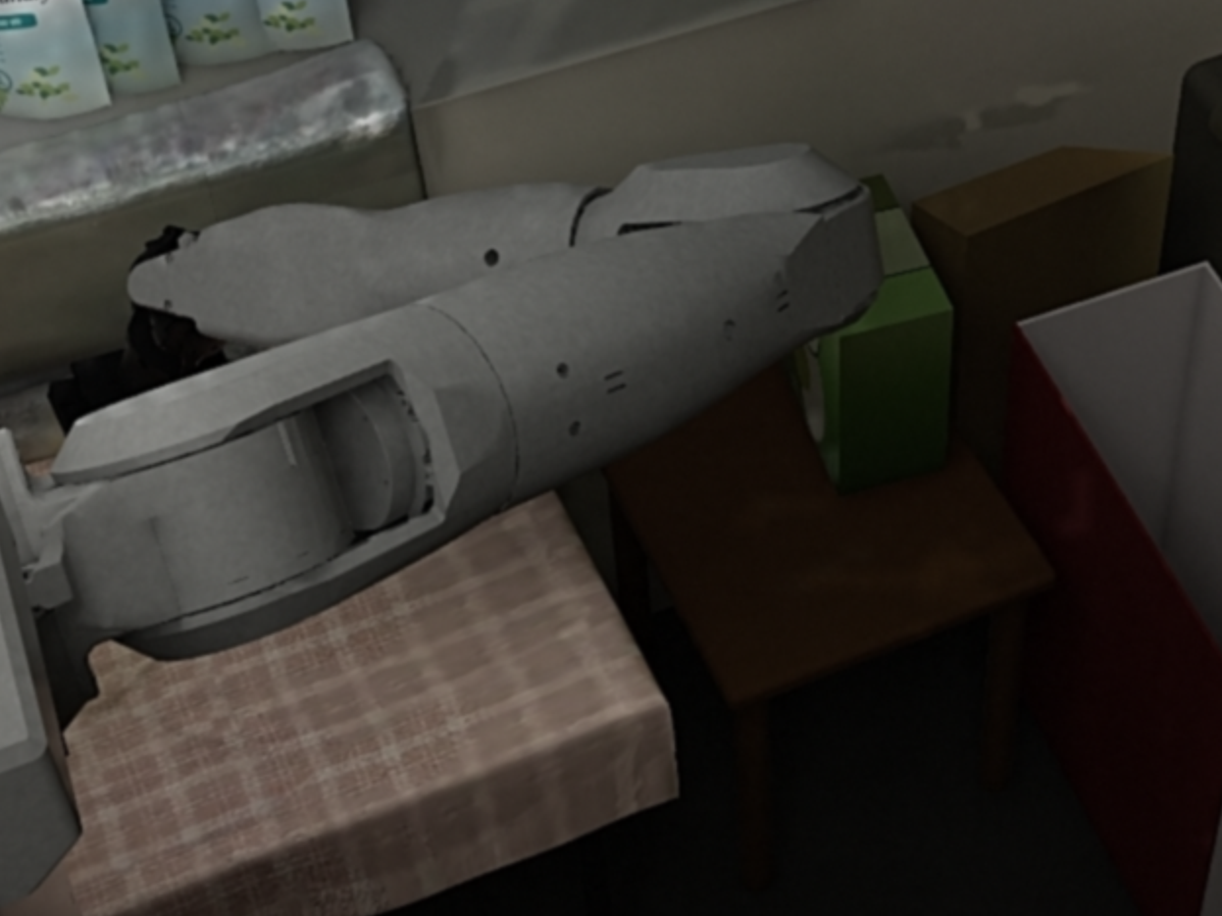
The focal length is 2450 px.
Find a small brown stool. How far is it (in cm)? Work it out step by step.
Location: (887, 583)
Edge pixels: (703, 660), (1019, 517)
Size in the image = √((1019 - 703)² + (660 - 517)²) = 347 px
True size ≈ 30.9 cm
Distance from the camera = focal length · true size / size in the image = 2450 · 30.9 / 347 = 218.2 cm
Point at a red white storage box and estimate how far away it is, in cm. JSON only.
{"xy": [1199, 687], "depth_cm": 195.8}
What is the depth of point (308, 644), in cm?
179.6
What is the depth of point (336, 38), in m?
1.970
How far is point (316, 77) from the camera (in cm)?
191.9
